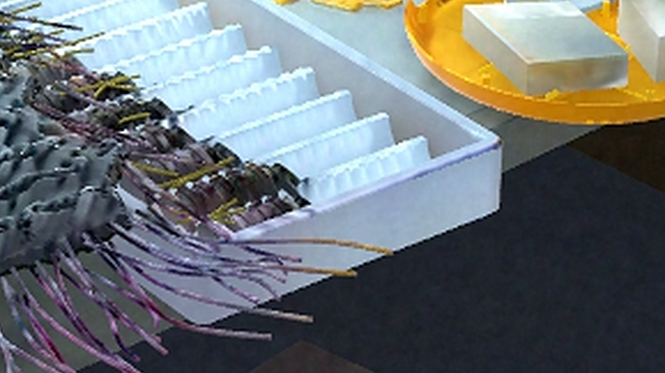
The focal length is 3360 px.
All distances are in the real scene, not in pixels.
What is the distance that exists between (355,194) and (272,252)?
0.053 meters

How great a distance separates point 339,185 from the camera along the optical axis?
5.482 feet

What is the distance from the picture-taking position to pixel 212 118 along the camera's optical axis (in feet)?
5.672

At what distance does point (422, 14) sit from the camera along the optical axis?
1837mm

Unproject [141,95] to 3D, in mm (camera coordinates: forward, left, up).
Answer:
(1737, 98, 47)

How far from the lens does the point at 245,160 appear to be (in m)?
1.705

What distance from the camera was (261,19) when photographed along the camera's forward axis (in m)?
1.791

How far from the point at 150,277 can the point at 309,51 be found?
0.829ft

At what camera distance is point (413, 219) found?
164.1cm

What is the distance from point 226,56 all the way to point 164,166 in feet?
0.547

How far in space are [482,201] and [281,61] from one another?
6.78 inches

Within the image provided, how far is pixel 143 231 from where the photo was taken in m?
1.592

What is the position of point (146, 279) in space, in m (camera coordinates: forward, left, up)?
(1.603, 0.089, -0.044)

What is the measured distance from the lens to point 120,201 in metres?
1.591

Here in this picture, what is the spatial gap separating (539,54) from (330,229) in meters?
0.228

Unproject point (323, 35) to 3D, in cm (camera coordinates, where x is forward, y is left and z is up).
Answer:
(175.6, 0.5, 7.9)

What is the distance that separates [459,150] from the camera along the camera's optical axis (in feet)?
5.417
